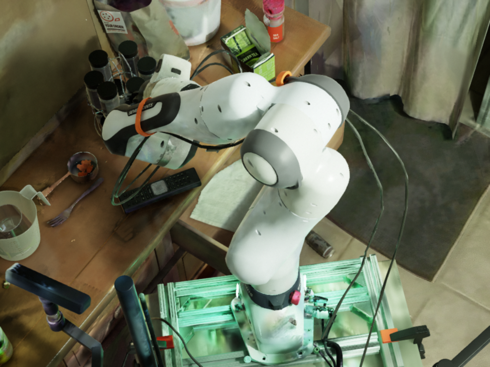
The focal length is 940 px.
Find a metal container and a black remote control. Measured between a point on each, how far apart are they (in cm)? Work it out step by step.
Metal container: pixel (89, 177), depth ≈ 221.3 cm
Black remote control: pixel (177, 186), depth ≈ 218.2 cm
Difference in the image plane ≈ 21.1 cm
Depth difference = 221.3 - 218.2 = 3.1 cm
Straight-line distance = √(difference in the image plane² + depth difference²) = √(21.1² + 3.1²) = 21.3 cm
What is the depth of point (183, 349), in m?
2.105
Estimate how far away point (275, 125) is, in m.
1.491
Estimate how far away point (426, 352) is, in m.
2.910
